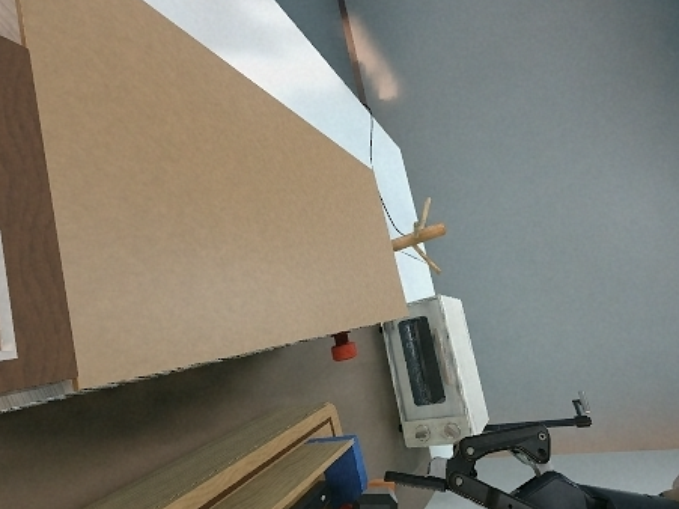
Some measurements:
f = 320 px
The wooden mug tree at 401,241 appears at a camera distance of 24.1 inches.
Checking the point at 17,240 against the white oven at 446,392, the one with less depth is the point at 17,240.
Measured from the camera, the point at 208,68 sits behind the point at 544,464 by 4.0 inches.
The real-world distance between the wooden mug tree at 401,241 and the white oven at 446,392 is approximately 15.9 inches.
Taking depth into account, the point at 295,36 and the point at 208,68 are 35.0 inches apart.
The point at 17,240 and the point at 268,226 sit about 5.5 inches from each other.
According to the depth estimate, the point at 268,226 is 10.4 inches from the camera.
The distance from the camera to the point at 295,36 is 40.4 inches.
